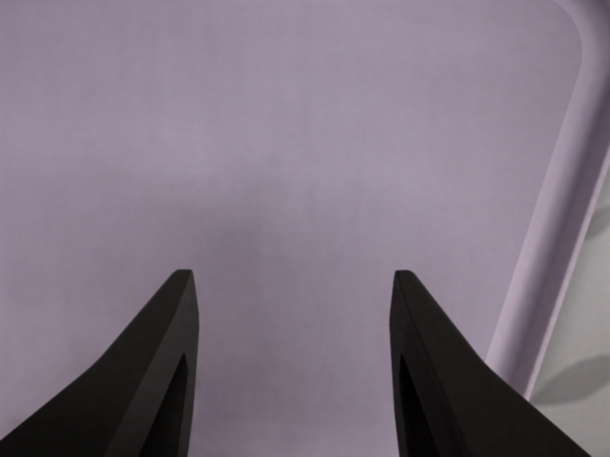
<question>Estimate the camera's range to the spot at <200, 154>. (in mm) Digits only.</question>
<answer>214</answer>
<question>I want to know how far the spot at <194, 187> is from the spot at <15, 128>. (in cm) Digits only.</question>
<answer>5.5</answer>
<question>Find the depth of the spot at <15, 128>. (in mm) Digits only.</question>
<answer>213</answer>
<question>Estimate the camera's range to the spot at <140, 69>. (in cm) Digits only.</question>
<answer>20.9</answer>
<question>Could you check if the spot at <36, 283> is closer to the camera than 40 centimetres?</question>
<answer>yes</answer>
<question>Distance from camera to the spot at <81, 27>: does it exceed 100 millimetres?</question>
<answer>yes</answer>
